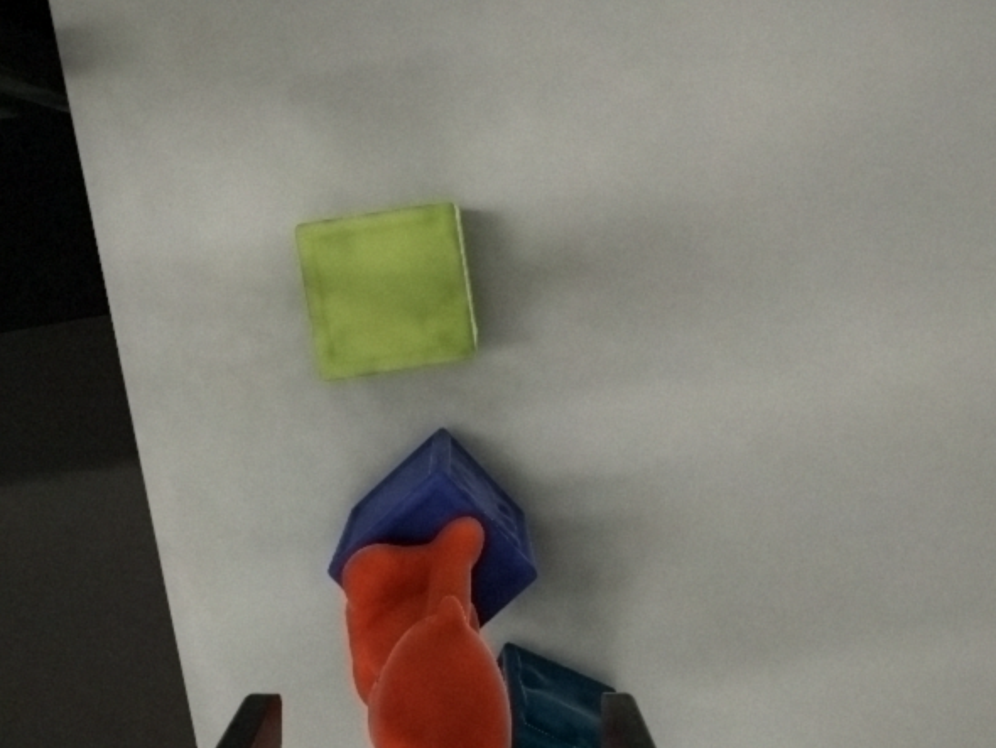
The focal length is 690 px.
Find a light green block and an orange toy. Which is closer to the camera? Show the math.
Light green block: pixel (404, 260), depth ≈ 23.2 cm
Orange toy: pixel (456, 689), depth ≈ 17.1 cm
Depths: 17.1 < 23.2
Closer: orange toy
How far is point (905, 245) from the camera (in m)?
0.286
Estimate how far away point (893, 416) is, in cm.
29.2
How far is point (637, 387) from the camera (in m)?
0.291
